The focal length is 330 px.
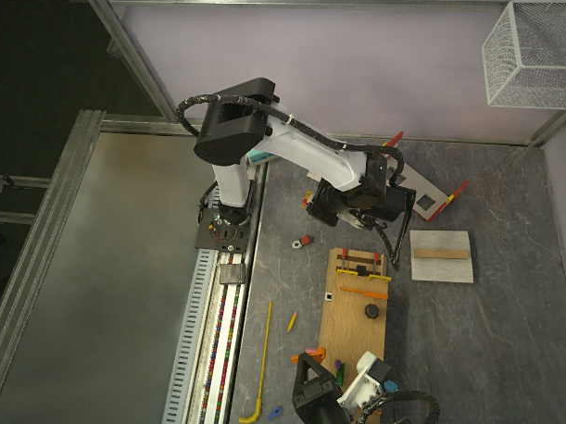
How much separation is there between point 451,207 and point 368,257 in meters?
0.26

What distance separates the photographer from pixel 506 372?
26.67 inches

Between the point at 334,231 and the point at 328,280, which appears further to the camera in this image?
the point at 334,231

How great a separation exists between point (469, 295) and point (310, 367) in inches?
16.64

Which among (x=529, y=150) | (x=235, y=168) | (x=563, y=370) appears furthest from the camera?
(x=529, y=150)

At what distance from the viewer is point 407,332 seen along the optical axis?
2.360 ft

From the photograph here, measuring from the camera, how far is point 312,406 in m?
0.45

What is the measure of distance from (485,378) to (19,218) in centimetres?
120.7

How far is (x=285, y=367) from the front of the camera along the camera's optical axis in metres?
0.71

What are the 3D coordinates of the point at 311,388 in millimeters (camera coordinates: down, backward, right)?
(246, -462, 40)

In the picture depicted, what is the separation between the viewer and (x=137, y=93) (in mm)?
2049

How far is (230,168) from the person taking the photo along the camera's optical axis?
1.804 feet

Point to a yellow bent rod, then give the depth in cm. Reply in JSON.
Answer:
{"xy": [257, 413], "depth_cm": 67.5}

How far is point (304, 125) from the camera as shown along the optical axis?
44.9 cm

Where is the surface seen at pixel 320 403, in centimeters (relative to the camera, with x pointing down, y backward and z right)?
(26.4, -45.7, 5.1)

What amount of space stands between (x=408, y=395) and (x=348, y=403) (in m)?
0.08

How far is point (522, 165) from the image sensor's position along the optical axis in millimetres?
849

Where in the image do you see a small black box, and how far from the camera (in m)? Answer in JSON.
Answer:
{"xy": [227, 274], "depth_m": 0.782}

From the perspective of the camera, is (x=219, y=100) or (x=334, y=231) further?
(x=334, y=231)
